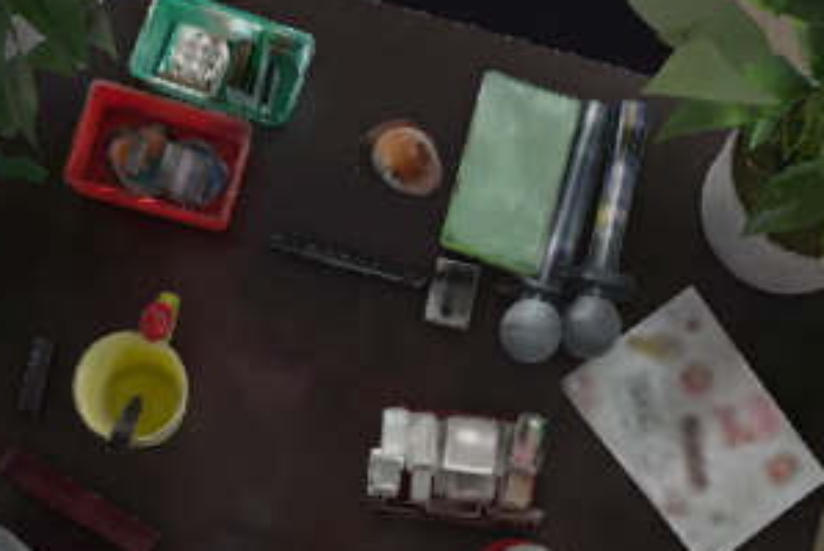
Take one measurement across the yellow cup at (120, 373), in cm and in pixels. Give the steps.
Real size ≈ 9.1 cm
Edge pixels: (75, 378), (182, 367)
Size in the image = √((182 − 75)² + (378 − 367)²) = 108 px
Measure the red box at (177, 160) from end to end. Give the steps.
Real size ≈ 15.1 cm
Edge pixels: (75, 132), (239, 177)
Size in the image = √((239 − 75)² + (177 − 132)²) = 170 px
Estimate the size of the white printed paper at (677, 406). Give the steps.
Real size ≈ 20.5 cm
Edge pixels: (624, 335), (765, 522)
Size in the image = √((765 − 624)² + (522 − 335)²) = 234 px
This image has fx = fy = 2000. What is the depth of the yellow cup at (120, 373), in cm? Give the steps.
Depth = focal length × real size ÷ size in the image = 2000 × 9.1 ÷ 108 = 168.5 cm
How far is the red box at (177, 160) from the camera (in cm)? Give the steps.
Depth = focal length × real size ÷ size in the image = 2000 × 15.1 ÷ 170 = 177.6 cm
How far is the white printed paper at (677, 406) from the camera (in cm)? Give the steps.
Depth = focal length × real size ÷ size in the image = 2000 × 20.5 ÷ 234 = 175.2 cm
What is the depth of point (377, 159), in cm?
179.9
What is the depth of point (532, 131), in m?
1.767
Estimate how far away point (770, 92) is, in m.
1.449
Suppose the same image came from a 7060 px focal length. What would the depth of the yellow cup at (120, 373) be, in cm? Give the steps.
Depth = focal length × real size ÷ size in the image = 7060 × 9.1 ÷ 108 = 594.9 cm
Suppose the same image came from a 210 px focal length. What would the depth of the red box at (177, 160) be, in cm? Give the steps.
Depth = focal length × real size ÷ size in the image = 210 × 15.1 ÷ 170 = 18.7 cm
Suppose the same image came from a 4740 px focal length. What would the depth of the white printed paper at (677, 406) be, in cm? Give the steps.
Depth = focal length × real size ÷ size in the image = 4740 × 20.5 ÷ 234 = 415.3 cm
